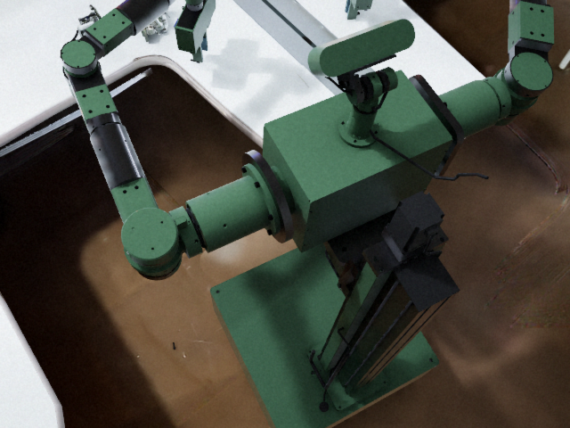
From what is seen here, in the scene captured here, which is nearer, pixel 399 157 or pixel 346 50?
pixel 346 50

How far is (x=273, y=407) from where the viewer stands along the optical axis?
1611mm

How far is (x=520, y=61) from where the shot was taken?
106.3 cm

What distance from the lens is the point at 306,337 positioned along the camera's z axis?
1705 millimetres

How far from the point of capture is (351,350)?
4.580 ft

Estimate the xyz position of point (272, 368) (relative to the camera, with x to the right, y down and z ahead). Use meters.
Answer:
(-0.037, 0.444, 1.659)

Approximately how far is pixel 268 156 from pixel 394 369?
0.940 metres

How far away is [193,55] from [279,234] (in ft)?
2.123

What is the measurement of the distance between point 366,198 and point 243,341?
85.0 cm

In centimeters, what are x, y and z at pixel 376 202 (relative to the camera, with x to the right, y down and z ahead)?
(16.3, -2.0, 103.0)

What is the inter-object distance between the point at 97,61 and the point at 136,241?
1.329 ft

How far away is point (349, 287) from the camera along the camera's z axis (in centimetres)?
109.1

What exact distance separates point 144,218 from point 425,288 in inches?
18.04

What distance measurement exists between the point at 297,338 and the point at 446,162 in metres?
0.840

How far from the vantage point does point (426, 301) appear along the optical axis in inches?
36.42

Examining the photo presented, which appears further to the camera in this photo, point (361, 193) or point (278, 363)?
point (278, 363)

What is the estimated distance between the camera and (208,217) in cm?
91.9

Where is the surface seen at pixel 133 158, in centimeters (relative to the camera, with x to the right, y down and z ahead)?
(-26.9, -9.8, 102.2)

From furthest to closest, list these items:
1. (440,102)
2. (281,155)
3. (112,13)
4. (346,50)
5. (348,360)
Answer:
(348,360), (112,13), (440,102), (281,155), (346,50)

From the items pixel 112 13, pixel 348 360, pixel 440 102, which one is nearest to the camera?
pixel 440 102

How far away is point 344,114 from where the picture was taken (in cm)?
96.1

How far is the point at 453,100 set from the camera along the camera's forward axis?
1046 mm

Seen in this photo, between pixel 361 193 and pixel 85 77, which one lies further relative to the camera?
pixel 85 77
